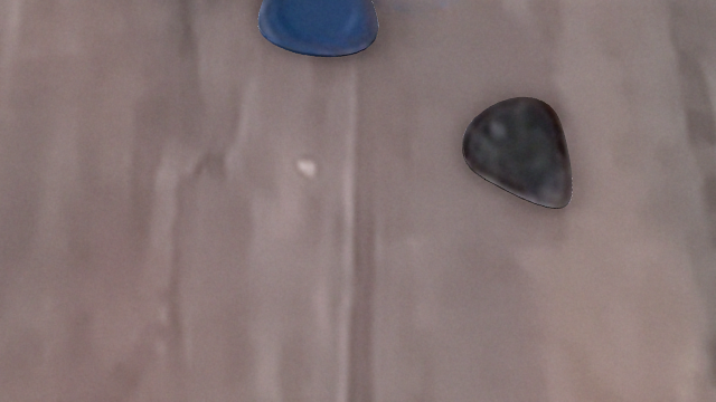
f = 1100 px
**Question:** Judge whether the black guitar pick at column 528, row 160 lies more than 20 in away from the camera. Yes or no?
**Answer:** No

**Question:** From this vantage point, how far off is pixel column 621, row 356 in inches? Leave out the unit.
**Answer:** 9.8

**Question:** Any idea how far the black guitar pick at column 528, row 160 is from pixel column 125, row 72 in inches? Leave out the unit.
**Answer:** 3.9

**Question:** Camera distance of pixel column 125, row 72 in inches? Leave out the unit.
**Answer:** 10.5

